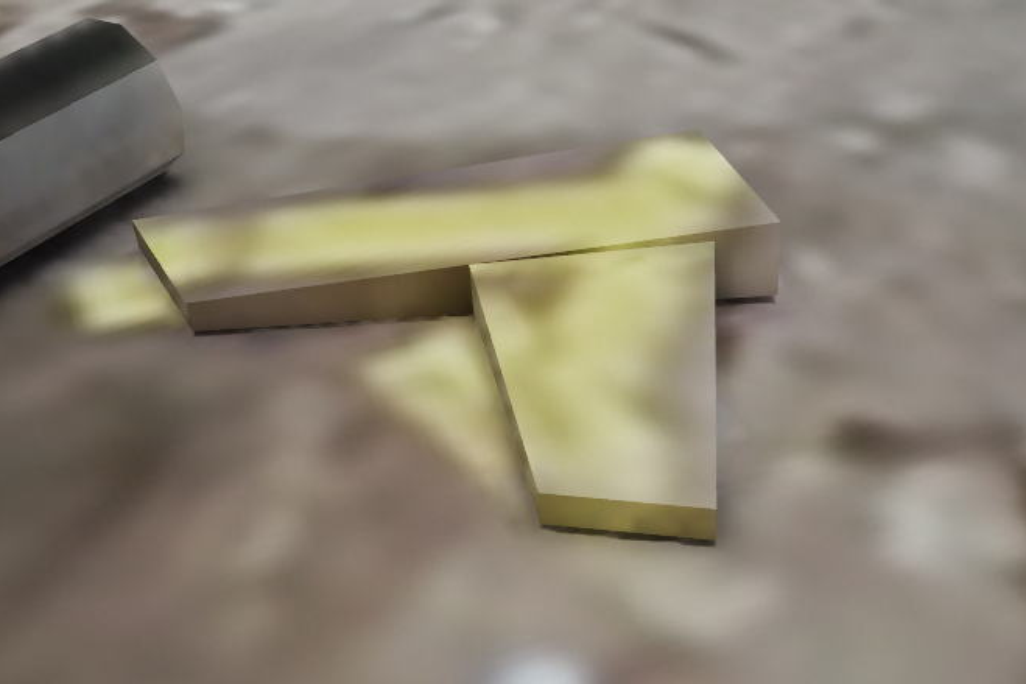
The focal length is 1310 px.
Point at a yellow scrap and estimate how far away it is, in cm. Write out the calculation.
Pixel: (234, 267)
Edges: (140, 249), (770, 210)
Span in the image = sqrt((770 - 140)^2 + (249 - 210)^2) = 631 px
Actual span ≈ 9.0 cm
Distance from the camera = focal length * actual span / span in the image = 1310 * 9.0 / 631 = 18.7 cm
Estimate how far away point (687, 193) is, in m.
0.185
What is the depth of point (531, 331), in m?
0.168
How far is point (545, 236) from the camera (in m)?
0.181
